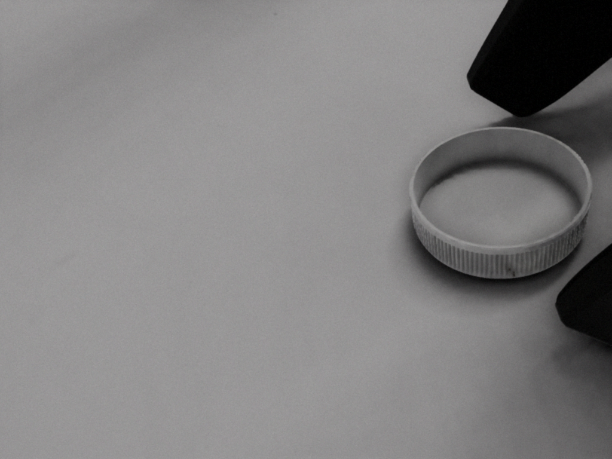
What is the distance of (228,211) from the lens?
18.4cm

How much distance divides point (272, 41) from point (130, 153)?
0.066m

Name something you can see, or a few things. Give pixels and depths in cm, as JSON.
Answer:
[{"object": "bottle cap", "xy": [517, 187], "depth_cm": 16.7}]

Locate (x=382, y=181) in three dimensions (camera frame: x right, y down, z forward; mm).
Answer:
(20, -12, 181)

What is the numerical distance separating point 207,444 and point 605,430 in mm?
76

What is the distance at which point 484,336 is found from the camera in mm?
143

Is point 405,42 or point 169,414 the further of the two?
point 405,42

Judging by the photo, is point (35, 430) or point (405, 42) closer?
point (35, 430)

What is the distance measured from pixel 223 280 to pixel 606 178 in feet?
0.315

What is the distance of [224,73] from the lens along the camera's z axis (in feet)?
0.757

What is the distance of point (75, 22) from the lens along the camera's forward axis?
0.911 ft

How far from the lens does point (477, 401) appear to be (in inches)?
5.26

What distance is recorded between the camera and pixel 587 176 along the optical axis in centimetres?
15.1

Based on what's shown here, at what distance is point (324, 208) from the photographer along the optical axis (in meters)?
0.178

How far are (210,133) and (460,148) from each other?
78 millimetres

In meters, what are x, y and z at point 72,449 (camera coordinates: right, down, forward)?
(-0.049, 0.046, 0.143)

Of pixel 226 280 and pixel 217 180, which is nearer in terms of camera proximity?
pixel 226 280

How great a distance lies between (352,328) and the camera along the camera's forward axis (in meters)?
0.151
